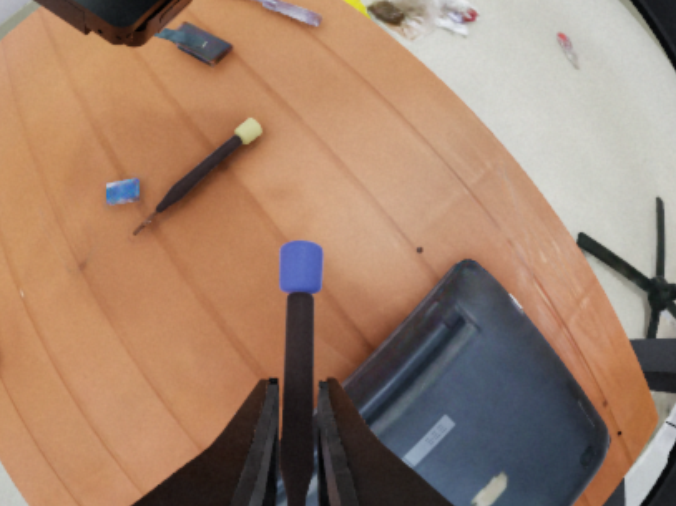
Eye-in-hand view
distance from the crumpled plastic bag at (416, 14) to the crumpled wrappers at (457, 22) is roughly 13cm
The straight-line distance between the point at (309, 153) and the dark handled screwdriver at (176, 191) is 9cm.
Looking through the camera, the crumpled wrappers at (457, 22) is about 82cm away.
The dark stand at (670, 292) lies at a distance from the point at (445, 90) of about 94cm.
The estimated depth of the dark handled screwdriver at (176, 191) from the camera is 19cm.
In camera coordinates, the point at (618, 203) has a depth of 78cm.
